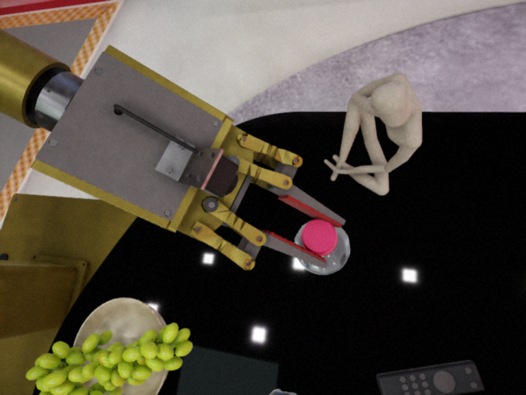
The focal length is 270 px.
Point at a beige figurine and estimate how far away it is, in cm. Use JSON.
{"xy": [390, 90], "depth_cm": 30.0}
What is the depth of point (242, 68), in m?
1.113
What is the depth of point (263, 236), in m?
0.208
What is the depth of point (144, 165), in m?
0.182
